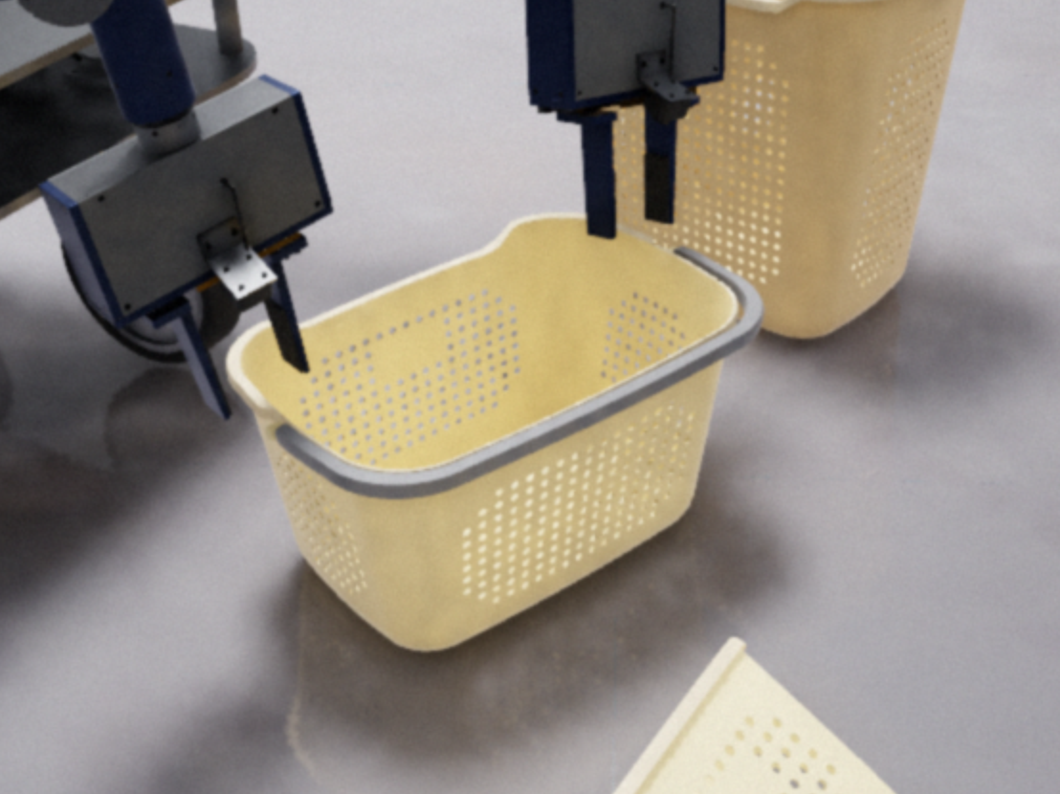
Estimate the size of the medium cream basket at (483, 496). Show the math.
True size ≈ 34.9 cm
Edge pixels: (287, 513), (763, 314)
Size in the image = sqrt((763 - 287)^2 + (513 - 314)^2) = 516 px
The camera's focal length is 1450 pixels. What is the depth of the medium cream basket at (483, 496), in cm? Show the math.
Depth = focal length * true size / size in the image = 1450 * 34.9 / 516 = 98.1 cm
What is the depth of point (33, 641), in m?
1.028
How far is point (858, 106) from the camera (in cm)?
113.1
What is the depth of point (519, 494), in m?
0.927
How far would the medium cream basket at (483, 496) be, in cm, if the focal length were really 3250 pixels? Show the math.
Depth = focal length * true size / size in the image = 3250 * 34.9 / 516 = 219.8 cm
